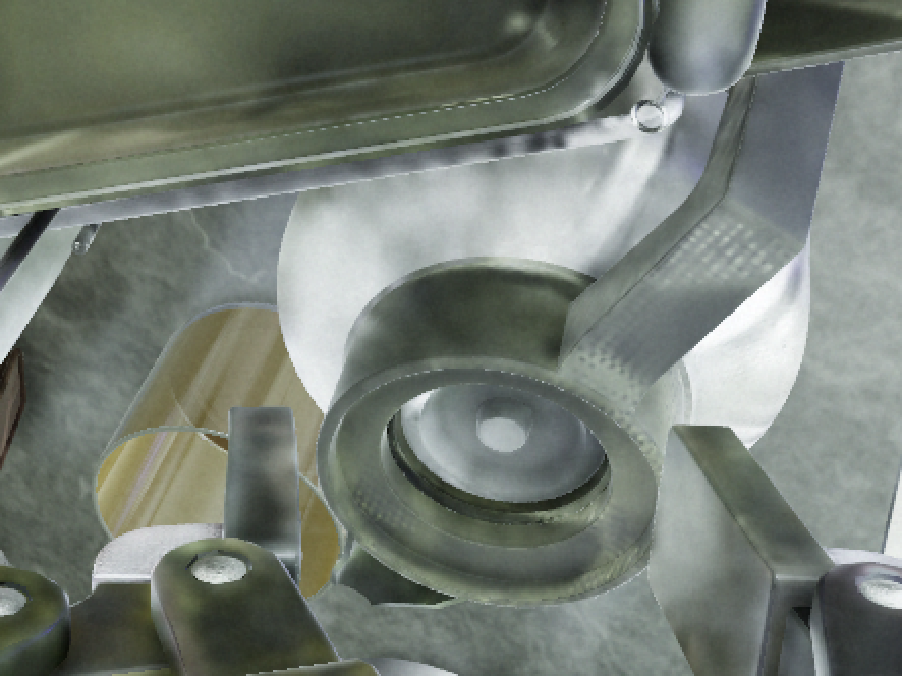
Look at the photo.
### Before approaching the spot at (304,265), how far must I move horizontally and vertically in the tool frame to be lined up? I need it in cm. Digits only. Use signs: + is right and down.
[-1.5, 4.9]

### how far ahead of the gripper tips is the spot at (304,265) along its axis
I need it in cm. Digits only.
25.9

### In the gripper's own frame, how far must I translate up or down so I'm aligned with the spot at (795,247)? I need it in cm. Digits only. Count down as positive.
1.3

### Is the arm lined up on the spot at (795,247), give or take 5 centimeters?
no

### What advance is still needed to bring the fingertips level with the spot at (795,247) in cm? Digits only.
15.1

